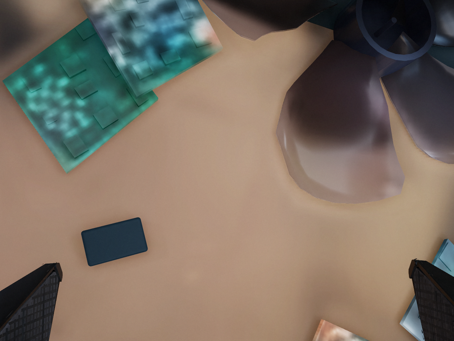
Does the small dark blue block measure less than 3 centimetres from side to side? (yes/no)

yes

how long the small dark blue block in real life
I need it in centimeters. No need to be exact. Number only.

2

